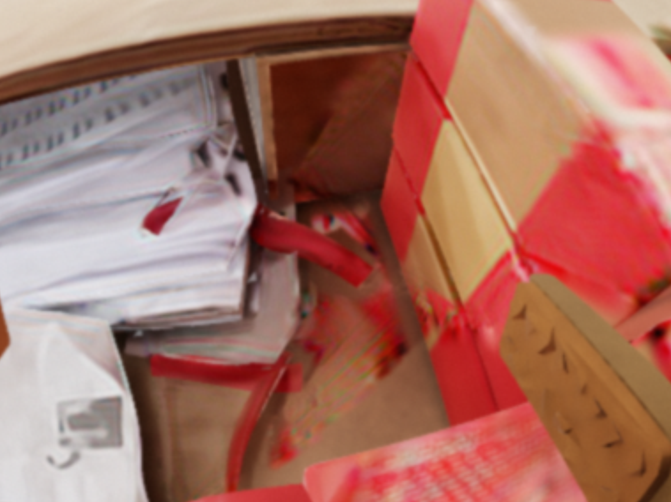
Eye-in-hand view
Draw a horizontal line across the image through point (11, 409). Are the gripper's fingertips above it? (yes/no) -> Yes.
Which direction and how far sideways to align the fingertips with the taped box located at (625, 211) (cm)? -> Should be 10.3 centimetres to the right.
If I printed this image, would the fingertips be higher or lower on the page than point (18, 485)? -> In the image, the fingertips appear higher than point (18, 485).
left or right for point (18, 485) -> Left, I think.
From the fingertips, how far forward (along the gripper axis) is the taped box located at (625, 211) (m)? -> 0.054 metres ahead.
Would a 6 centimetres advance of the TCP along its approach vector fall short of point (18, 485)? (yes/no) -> Yes.
